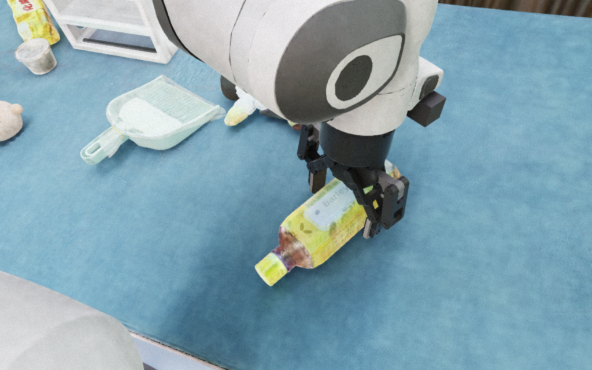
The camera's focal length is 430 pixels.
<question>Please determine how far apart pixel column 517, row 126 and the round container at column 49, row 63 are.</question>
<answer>81.1 cm.</answer>
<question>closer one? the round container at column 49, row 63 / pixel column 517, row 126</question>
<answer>Pixel column 517, row 126.</answer>
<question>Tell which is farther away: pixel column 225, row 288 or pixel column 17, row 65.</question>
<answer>Pixel column 17, row 65.</answer>
